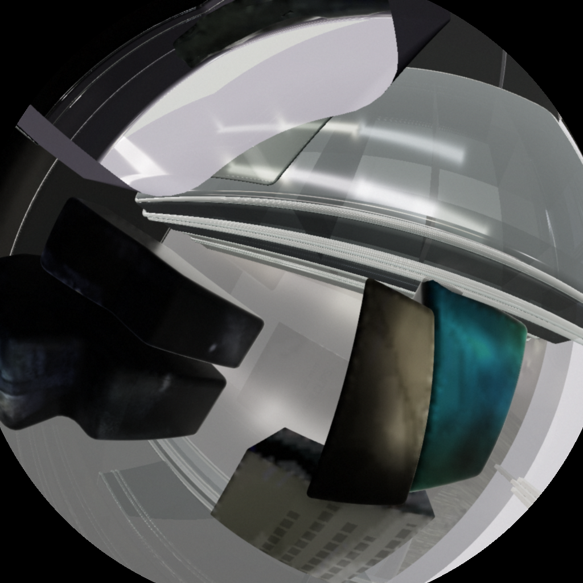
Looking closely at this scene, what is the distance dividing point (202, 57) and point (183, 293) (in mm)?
120

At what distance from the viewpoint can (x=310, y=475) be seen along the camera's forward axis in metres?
0.053

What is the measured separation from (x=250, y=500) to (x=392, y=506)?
0.156ft

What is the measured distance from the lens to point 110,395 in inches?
2.03

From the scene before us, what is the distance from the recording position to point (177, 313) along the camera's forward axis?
70mm

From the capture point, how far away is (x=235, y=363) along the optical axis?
0.324ft

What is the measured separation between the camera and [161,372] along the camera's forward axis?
0.231 feet

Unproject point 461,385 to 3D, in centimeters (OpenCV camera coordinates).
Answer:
(3.9, 2.2, 3.7)

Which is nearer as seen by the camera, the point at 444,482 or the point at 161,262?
the point at 444,482

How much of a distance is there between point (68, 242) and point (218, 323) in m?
0.068

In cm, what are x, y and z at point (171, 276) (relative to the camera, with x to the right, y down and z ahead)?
(-4.0, -0.5, 6.6)

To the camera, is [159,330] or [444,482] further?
[159,330]

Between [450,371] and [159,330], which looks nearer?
[450,371]

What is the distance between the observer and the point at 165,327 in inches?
2.68

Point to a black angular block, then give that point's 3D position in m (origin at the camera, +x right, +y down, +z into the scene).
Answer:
(164,296), at (-0.042, 0.002, 0.066)

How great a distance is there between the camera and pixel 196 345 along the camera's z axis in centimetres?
8.0

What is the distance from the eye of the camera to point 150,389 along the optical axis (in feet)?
0.212
